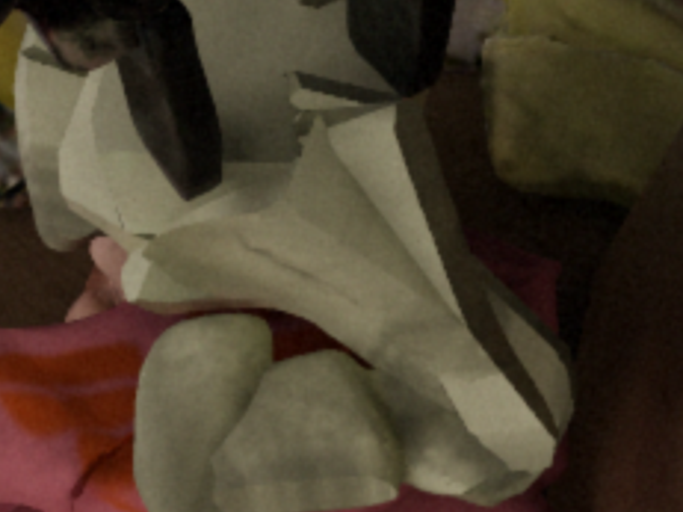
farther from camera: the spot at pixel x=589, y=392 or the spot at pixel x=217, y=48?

spot at pixel x=589, y=392

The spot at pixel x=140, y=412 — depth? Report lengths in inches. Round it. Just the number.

6

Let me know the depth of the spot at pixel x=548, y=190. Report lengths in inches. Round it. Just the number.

14

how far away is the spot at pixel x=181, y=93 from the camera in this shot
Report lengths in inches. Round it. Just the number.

4

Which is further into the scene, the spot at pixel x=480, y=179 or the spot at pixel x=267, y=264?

spot at pixel x=480, y=179

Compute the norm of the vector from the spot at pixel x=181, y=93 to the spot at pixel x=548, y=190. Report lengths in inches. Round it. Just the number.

12

